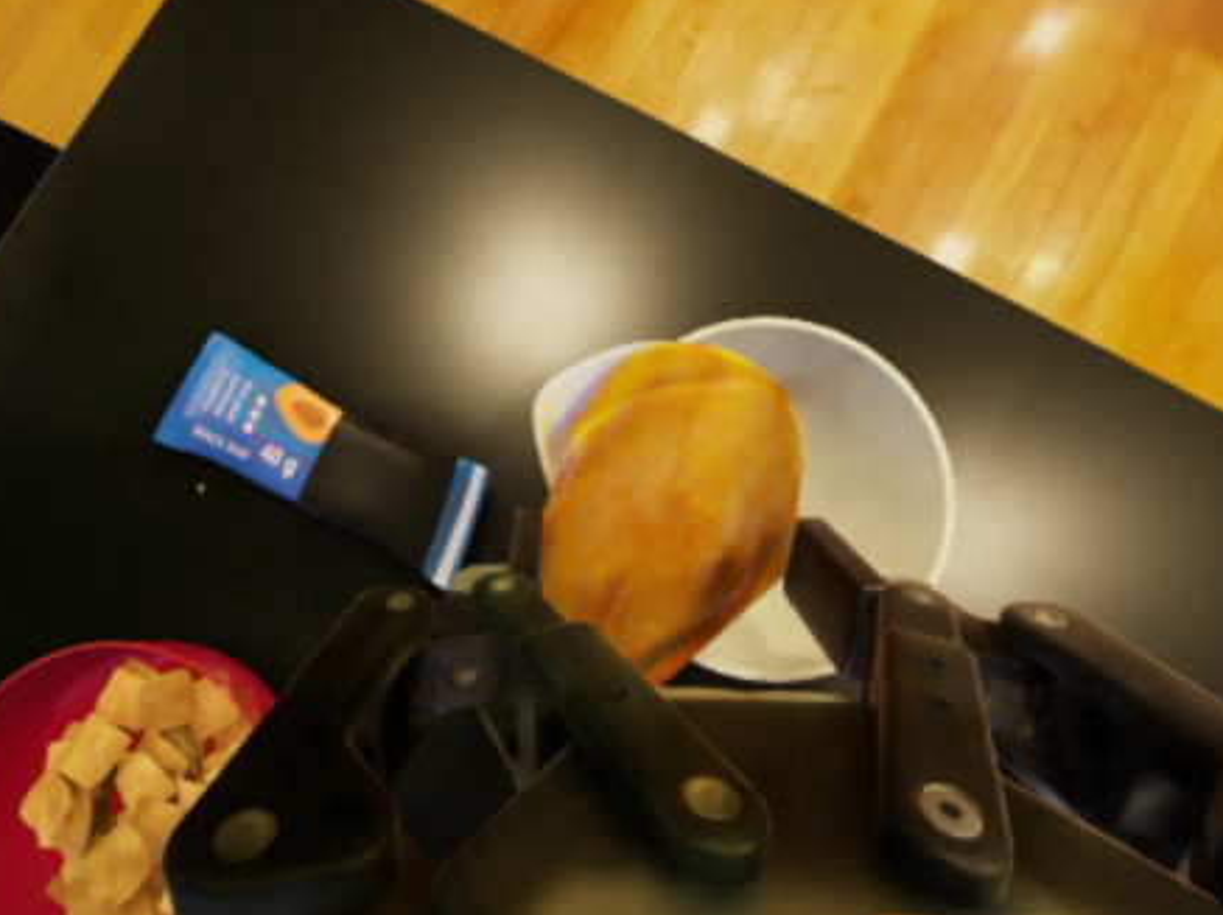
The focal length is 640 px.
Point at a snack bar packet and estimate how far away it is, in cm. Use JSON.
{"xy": [216, 423], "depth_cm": 25.7}
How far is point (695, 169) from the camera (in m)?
0.278
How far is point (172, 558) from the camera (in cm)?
26.6
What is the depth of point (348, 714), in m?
0.085
